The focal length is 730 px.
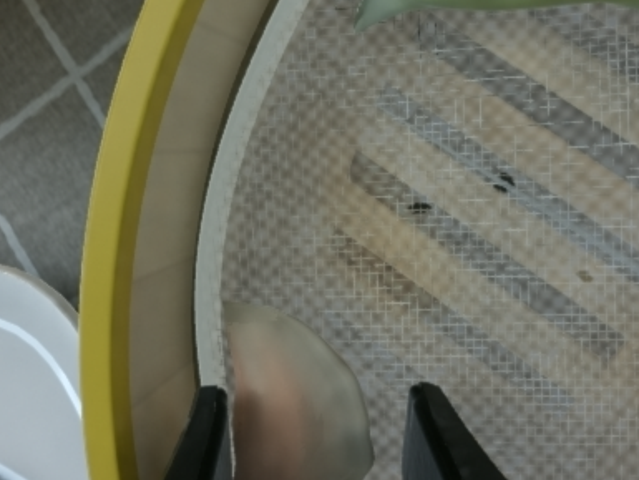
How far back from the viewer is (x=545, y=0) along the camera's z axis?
0.110m

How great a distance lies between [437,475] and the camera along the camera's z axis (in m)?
0.106

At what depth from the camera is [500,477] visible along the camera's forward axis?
0.103 m

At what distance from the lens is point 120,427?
0.113 meters

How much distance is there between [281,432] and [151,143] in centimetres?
5.2

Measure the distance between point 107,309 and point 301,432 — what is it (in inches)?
1.54

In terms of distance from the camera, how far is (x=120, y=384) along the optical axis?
0.113m

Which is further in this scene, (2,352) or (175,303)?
(2,352)

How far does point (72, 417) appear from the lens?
0.579 ft

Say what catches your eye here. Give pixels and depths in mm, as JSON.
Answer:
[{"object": "pale pink dumpling", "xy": [278, 474], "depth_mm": 121}]

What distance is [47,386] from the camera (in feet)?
0.580

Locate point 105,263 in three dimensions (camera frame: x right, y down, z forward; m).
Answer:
(-0.032, 0.004, 0.109)

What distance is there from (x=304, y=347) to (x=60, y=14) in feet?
0.361

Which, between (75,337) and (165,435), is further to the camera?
(75,337)

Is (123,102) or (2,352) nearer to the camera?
(123,102)

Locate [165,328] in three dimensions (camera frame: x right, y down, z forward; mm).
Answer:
(-28, 16, 130)

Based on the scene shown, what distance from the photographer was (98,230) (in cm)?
10.8

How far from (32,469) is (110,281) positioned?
10.1cm
